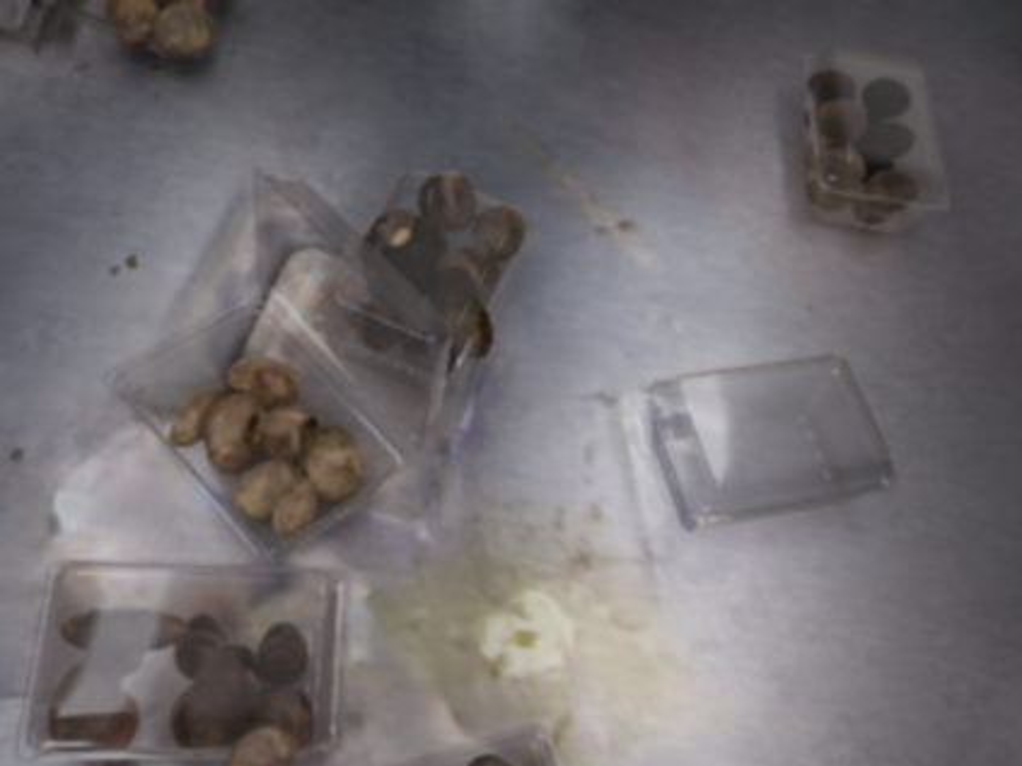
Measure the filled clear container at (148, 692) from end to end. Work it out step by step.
Physical span ≈ 16.3 cm
Endpoints: (29, 665), (347, 681)
Span in the image = √((347 − 29)² + (681 − 665)²) = 318 px
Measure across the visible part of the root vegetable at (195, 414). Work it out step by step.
Physical span ≈ 4.1 cm
Endpoints: (180, 446), (208, 389)
Span in the image = √((208 − 180)² + (446 − 389)²) = 64 px
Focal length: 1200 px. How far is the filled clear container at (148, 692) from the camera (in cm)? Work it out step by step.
Distance from the camera = focal length × physical span / span in the image = 1200 × 16.3 / 318 = 61.5 cm
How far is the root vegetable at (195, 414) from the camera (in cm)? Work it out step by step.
Distance from the camera = focal length × physical span / span in the image = 1200 × 4.1 / 64 = 76.9 cm
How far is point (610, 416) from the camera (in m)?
0.87
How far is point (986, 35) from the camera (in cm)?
121.4
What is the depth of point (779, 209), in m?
1.02
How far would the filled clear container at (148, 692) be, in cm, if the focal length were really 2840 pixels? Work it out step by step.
Distance from the camera = focal length × physical span / span in the image = 2840 × 16.3 / 318 = 145.6 cm
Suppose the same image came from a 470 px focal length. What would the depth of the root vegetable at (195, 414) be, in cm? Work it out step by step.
Distance from the camera = focal length × physical span / span in the image = 470 × 4.1 / 64 = 30.1 cm
